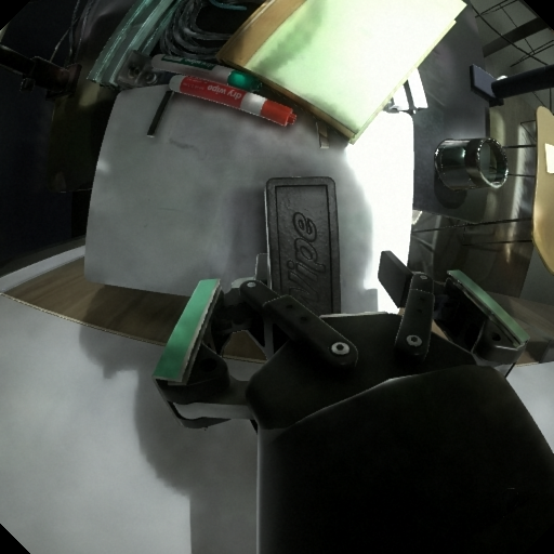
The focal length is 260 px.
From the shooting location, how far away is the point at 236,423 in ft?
0.894

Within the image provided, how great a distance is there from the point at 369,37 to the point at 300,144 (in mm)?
117

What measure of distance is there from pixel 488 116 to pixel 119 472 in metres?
0.610

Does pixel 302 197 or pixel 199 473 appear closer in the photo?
pixel 302 197

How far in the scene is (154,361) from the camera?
348mm

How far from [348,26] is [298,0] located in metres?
0.053

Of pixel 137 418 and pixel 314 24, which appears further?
pixel 137 418

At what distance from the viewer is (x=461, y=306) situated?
0.113m

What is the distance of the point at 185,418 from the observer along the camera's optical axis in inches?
2.97

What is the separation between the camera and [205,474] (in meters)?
0.196

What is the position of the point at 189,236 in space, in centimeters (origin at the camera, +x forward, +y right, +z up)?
(19.9, -7.1, 3.3)

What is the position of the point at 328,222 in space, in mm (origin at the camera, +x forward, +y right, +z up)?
(174, 36, 38)

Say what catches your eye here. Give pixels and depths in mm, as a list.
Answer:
- green marker (183,64): 166 mm
- dark thin bar (170,93): 179 mm
- chair (545,221): 436 mm
- glass (467,154): 183 mm
- red marker (239,97): 171 mm

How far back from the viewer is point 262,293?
0.110m

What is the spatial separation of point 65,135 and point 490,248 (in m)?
1.941

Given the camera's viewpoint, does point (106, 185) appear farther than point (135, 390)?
No

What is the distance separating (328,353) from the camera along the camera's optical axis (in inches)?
2.86

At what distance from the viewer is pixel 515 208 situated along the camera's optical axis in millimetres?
1148
